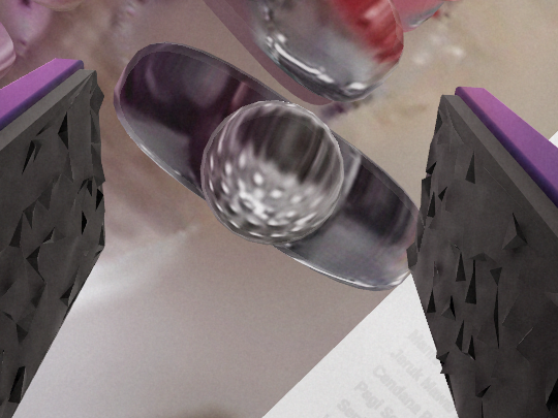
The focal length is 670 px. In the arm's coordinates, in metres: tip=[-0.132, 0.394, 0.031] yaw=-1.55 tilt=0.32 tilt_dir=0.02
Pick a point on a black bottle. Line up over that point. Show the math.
Black bottle: pixel (344, 235)
Spot straight below the gripper: (264, 169)
Offset right in the image ≈ 0.017 m
Offset up in the image ≈ -0.013 m
Image right, in the arm's axes = (cos(yaw), sin(yaw)) = (cos(-1.55), sin(-1.55)) = (0.021, -1.000)
Image up, in the arm's axes = (-sin(yaw), cos(yaw)) = (1.000, 0.021)
Move = offset right × image right + offset up × image up = 0.017 × (0.021, -1.000) + (-0.013) × (1.000, 0.021) = (-0.013, -0.017) m
Target = tip + move = (-0.132, 0.394) + (-0.013, -0.017) = (-0.145, 0.377) m
Length of the move = √((-0.013)² + (-0.017)²) = 0.021 m
Lined up before moving (within 0.02 m)? 0.021 ≥ 0.02, so no
